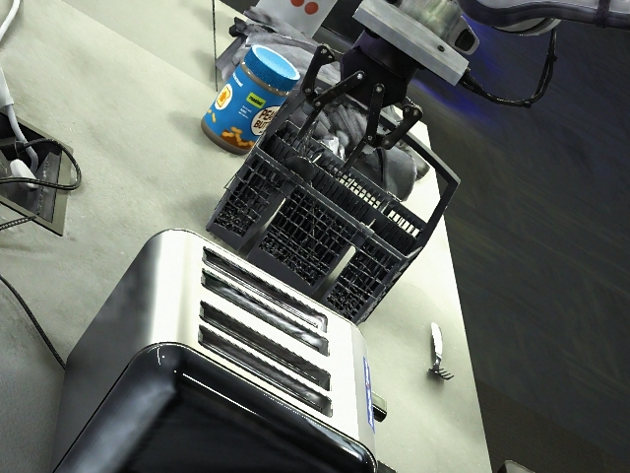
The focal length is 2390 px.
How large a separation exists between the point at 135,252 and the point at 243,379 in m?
0.587

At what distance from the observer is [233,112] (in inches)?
117.30

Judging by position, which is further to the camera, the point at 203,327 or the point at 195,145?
the point at 195,145

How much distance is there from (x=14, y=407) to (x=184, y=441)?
8.57 inches

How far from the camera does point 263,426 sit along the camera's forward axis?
2022mm

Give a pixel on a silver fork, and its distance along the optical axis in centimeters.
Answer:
(439, 338), 288.9 centimeters

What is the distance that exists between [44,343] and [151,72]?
2.754 feet

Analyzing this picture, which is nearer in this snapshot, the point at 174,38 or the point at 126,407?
the point at 126,407

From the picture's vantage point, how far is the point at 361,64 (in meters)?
2.662

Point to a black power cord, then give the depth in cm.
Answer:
(10, 150), 266.2 cm

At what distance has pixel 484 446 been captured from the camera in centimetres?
271.8

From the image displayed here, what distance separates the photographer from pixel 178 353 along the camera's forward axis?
79.09 inches

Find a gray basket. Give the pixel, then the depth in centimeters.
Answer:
(383, 236), 278.1 centimeters

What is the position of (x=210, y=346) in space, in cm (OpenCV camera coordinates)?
(-9.1, 9.5, 207.7)

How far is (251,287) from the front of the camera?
2232 millimetres

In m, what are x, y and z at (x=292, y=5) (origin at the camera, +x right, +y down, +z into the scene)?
(-0.031, -0.323, 3.341)

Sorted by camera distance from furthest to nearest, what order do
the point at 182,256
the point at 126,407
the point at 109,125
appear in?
the point at 109,125, the point at 182,256, the point at 126,407

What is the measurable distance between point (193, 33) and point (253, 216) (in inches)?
24.99

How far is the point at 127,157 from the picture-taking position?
2800mm

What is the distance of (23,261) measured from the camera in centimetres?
241.7
